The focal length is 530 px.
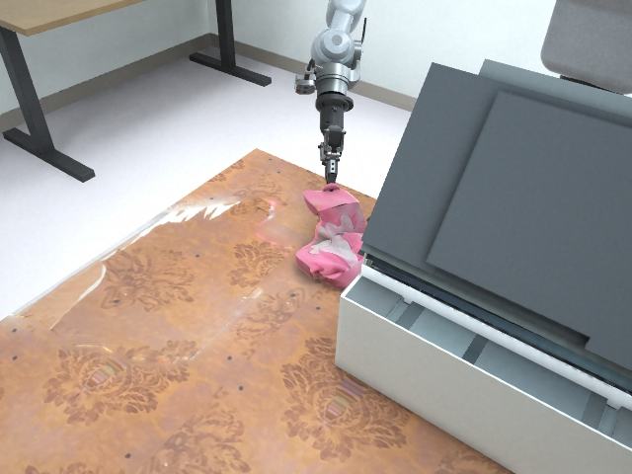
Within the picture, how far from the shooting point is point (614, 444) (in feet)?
1.92

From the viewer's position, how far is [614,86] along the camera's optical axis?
1.02 metres

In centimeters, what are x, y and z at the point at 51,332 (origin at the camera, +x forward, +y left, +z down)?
(87.8, 43.4, 15.7)

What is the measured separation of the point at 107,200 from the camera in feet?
7.76

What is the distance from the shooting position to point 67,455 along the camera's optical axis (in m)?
0.72

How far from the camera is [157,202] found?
7.760 feet

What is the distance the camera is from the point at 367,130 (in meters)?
2.90

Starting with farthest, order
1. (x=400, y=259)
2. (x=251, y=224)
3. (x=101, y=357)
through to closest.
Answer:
(x=251, y=224) → (x=101, y=357) → (x=400, y=259)

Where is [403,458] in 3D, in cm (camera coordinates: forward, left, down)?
(72.9, -11.9, 30.3)

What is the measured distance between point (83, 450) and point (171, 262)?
0.38 metres

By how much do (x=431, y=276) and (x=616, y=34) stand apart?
637 millimetres

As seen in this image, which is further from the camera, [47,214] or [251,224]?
[47,214]

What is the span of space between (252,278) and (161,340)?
0.648 ft

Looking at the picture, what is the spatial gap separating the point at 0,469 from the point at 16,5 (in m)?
2.03

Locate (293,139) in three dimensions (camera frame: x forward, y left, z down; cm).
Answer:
(281.0, 11.7, -51.2)

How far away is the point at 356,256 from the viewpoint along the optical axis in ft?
3.25

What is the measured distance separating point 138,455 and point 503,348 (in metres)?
0.50

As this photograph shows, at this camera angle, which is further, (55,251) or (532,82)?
(55,251)

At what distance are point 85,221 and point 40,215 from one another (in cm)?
20.2

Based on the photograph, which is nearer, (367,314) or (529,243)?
(529,243)

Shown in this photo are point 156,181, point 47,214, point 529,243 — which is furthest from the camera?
point 156,181

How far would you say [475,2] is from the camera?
100.83 inches

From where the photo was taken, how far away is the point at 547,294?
0.60 meters
